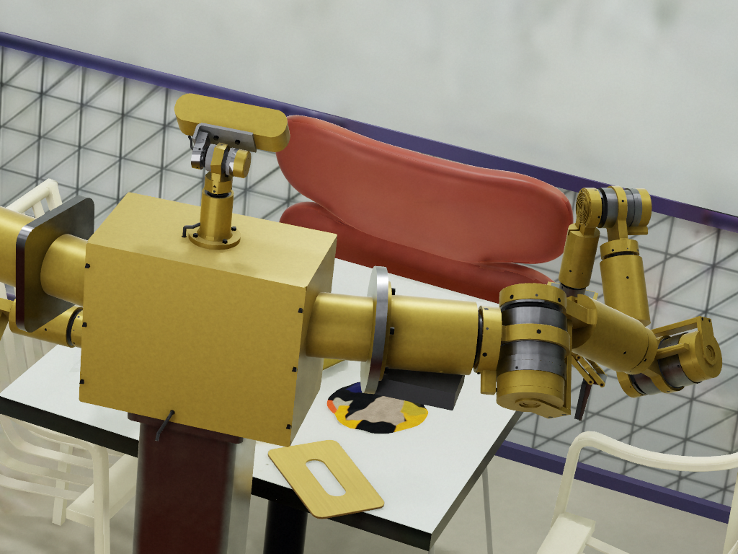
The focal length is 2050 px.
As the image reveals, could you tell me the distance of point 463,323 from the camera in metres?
2.781

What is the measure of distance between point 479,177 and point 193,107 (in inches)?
48.17

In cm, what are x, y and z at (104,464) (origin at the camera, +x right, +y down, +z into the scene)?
(-47.8, 33.9, 371.3)

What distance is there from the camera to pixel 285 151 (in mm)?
4127

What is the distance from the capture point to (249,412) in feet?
9.192

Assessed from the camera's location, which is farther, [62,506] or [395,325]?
[62,506]

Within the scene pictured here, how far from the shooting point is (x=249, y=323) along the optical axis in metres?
2.740

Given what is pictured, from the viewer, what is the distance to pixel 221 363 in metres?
2.777

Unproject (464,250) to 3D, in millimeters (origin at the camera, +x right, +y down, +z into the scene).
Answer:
(187, -52, 4014)

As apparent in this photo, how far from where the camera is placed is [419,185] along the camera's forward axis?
395.7 cm

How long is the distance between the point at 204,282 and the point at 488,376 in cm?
41.2

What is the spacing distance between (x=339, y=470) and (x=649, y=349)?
0.653 meters

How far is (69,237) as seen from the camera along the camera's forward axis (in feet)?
9.404

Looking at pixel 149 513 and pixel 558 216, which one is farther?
pixel 558 216

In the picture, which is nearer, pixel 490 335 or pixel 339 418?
pixel 490 335

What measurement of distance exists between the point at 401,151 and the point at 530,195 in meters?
0.268

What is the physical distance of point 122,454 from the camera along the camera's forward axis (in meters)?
3.985
